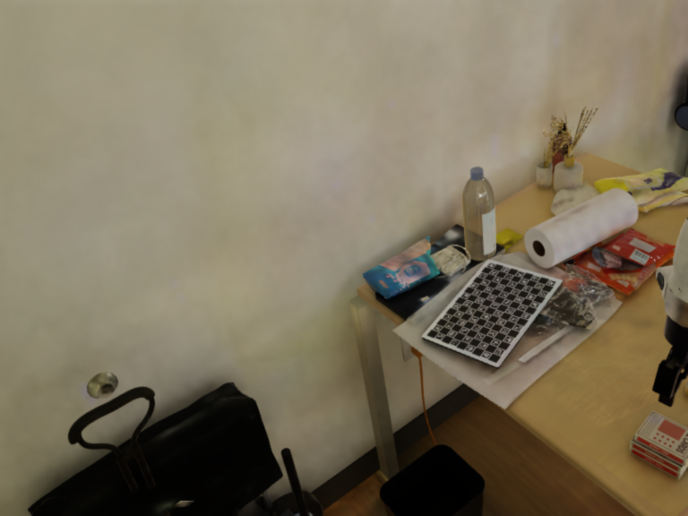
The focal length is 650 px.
From the lens, the spot at (193, 389) is about 5.1ft away.
The real-world distance between the black flat case at pixel (405, 303) and the black folding wagon at pixel (221, 443) is approximately 1.8ft.
From the viewpoint of this photo, the black flat case at pixel (405, 303) is 5.2ft away.
Ranking the white sheet at pixel (511, 373) and the white paper towel roll at pixel (582, 217) by depth, the farther comes out as the white paper towel roll.
Ranking the spot at (315, 379) and the spot at (64, 421) by depth, the farther comes out as the spot at (315, 379).
The camera is separated from the black folding wagon at pixel (221, 443) by 4.8ft.
Depth comparison of the spot at (499, 323) and the spot at (60, 268): the farther is the spot at (499, 323).
The photo places the spot at (3, 495) at a depth of 4.5ft.
